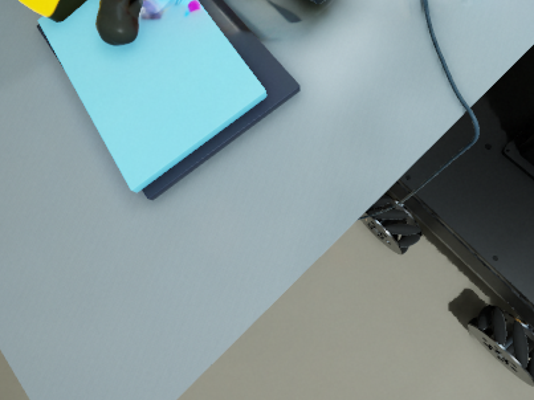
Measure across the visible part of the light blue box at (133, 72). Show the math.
Real span ~ 18.5 cm
Edges: (86, 107), (210, 16)
Span in the image = sqrt((210 - 86)**2 + (107 - 16)**2) = 154 px
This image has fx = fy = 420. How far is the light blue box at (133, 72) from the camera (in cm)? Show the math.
Depth = focal length * real span / span in the image = 420 * 18.5 / 154 = 50.5 cm
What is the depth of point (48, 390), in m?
0.448
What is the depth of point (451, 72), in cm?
46.7
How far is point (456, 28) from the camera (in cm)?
48.0
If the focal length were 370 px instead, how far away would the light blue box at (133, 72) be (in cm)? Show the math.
Depth = focal length * real span / span in the image = 370 * 18.5 / 154 = 44.4 cm
